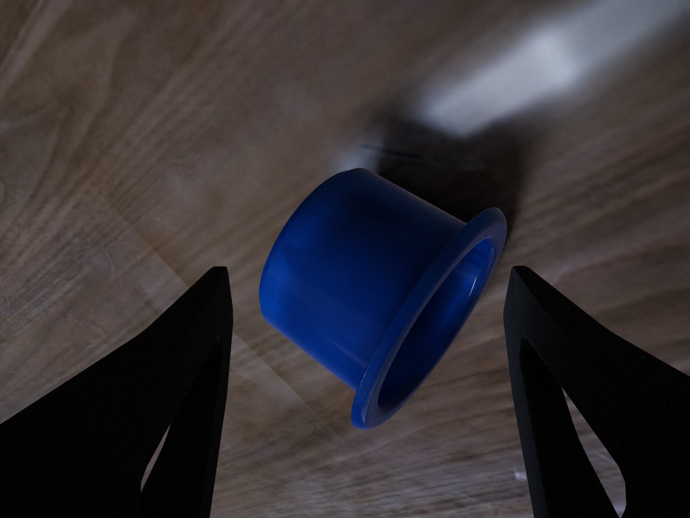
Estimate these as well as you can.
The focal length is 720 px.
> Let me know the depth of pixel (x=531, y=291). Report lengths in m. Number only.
0.130
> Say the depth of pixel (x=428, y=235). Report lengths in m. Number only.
0.200
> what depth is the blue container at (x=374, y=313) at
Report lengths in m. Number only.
0.193
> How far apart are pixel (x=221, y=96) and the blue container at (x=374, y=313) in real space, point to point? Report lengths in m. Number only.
0.105
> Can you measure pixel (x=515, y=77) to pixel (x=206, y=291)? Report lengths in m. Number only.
0.119
